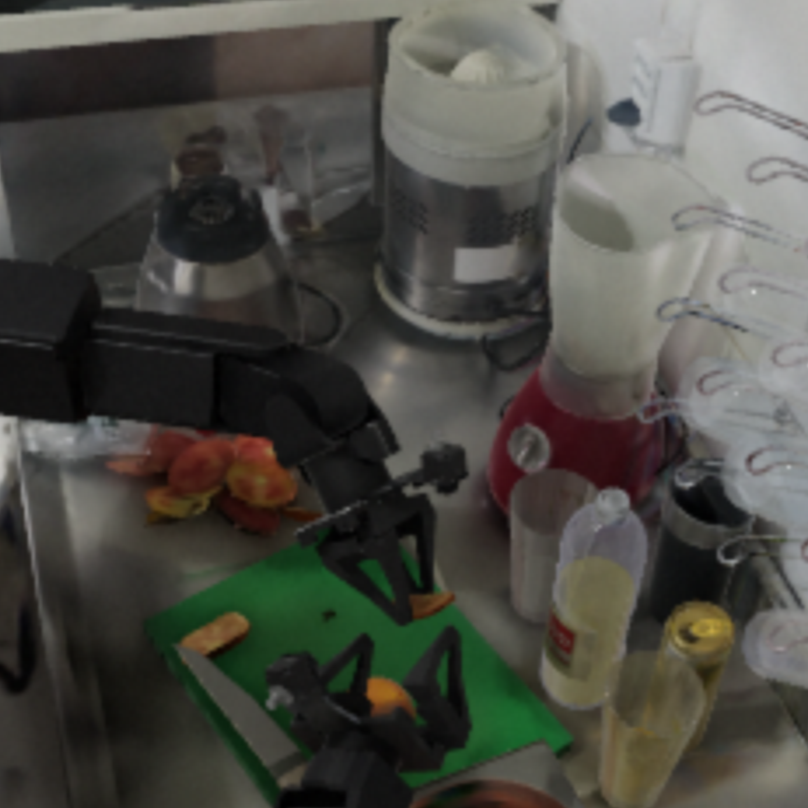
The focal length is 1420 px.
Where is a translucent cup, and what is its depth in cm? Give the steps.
Position in the image: (659, 701)
Endpoints: (602, 729), (692, 733)
Span in the image = √((692 − 602)² + (733 − 729)²) = 90 px
True span ≈ 7.5 cm
Depth = focal length × true span / span in the image = 1420 × 7.5 / 90 = 118.3 cm
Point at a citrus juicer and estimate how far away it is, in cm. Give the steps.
Position in the image: (414, 124)
Endpoints: (384, 89), (565, 89)
Span in the image = 565 − 384 = 181 px
True span ≈ 18.9 cm
Depth = focal length × true span / span in the image = 1420 × 18.9 / 181 = 148.3 cm
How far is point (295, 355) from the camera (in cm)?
110.3
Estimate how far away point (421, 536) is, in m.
1.10
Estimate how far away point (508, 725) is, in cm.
126.3
